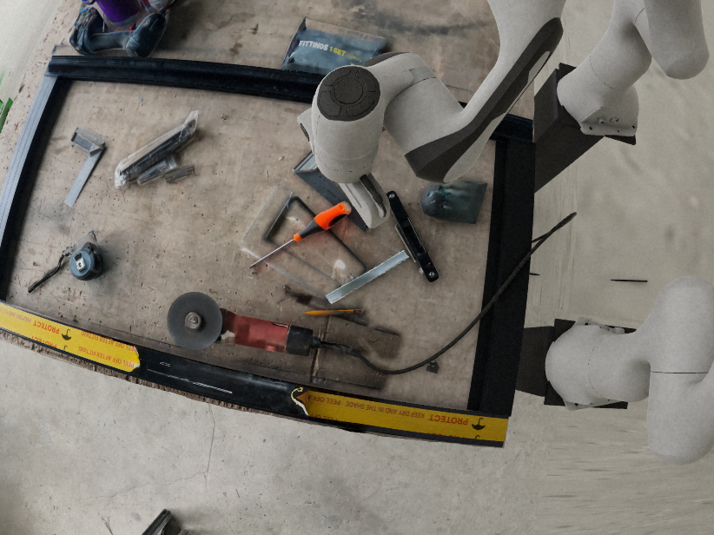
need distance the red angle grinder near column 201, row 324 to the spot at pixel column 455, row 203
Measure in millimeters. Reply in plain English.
~507 mm
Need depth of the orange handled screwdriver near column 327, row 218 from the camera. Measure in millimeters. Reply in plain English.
805 mm or so.
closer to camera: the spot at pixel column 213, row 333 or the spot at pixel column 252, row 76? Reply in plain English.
The spot at pixel column 213, row 333 is nearer.
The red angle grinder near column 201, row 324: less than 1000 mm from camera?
yes
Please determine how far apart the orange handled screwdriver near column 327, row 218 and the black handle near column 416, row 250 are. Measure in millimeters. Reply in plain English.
About 173 mm apart.
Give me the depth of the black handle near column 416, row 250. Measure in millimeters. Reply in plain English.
818 mm, roughly.
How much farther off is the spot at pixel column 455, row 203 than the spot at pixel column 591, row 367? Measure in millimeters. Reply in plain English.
163 mm.
